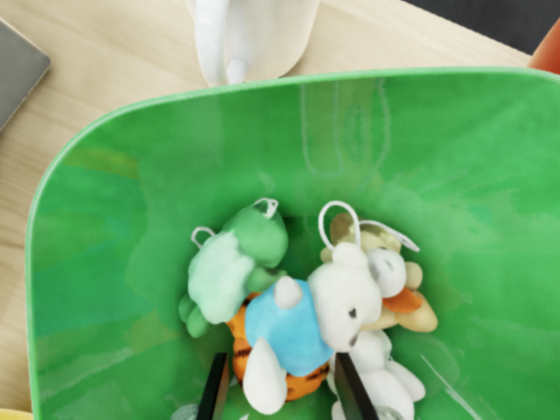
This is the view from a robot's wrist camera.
Please give the horizontal and the vertical move that line up the jaws with point (x=60, y=51). I need it in cm. Round it. -> 15 cm left; 19 cm up
hmm, point (x=170, y=35)... left of my hand or right? -> Left
Would the hand remain short of point (x=170, y=35) following a 3.5 cm forward move along its axis? Return a boolean. -> True
Report the distance point (x=42, y=118) lies ahead of the fingertips along the gripper's heading. I need it in cm. Round it. -> ~4 cm
Is point (x=42, y=118) right of the gripper or left of it? -> Left
